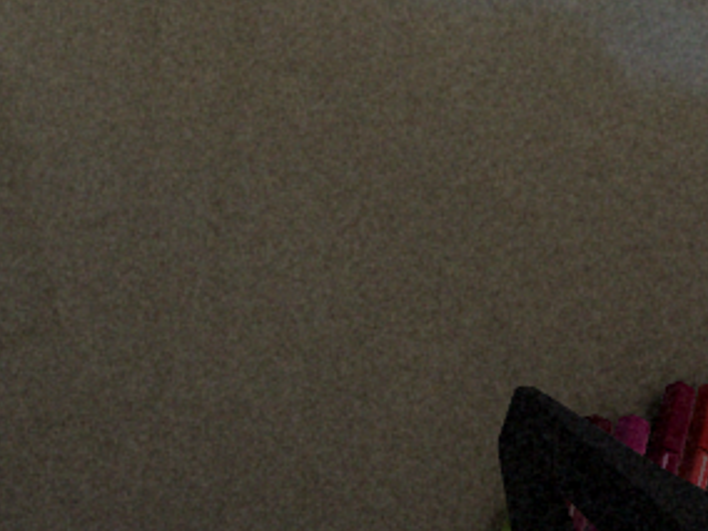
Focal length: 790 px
The surface at (554, 454) is how far from the camera? Tell me briefly.
Around 11.2 cm.

How far into the scene is the surface at (350, 380), counting from the camera? Tell me briefly.
Maybe 23.8 cm.

Given 28 cm, is the surface at (103, 390) nearer the camera than that?
Yep.

If I drew a straight line from the surface at (529, 73) to the surface at (337, 195), how long would it be? Tell me briefly.
Around 12.4 cm, point to point.

Would you say the surface at (529, 73) lies more than 20 cm from where the camera is?
Yep.

Now find how far the surface at (46, 457) is from the surface at (350, 380). Tell me briefly.
Roughly 9.4 cm.

Is the surface at (337, 195) or the surface at (46, 457) the nearer one? Tell me briefly.
The surface at (46, 457) is closest.

